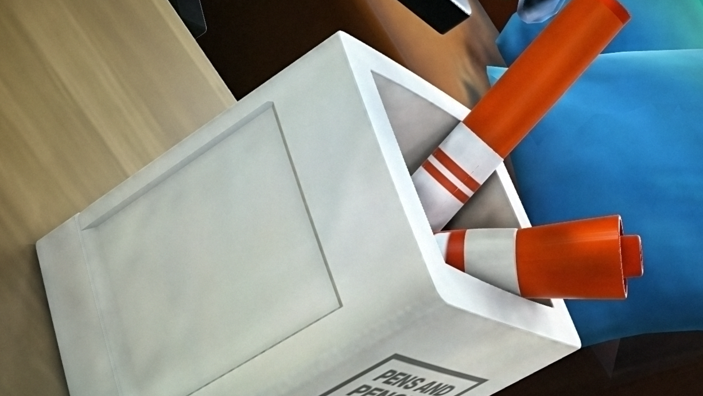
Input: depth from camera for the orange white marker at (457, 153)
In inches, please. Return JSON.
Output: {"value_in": 12.6}
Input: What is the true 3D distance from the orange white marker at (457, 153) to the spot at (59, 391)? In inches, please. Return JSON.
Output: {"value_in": 4.2}
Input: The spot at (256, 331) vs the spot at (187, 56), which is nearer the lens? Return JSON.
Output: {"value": "spot at (256, 331)"}
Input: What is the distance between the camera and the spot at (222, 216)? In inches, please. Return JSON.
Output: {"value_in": 11.6}
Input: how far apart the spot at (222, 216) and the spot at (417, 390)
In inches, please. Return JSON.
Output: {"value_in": 2.3}
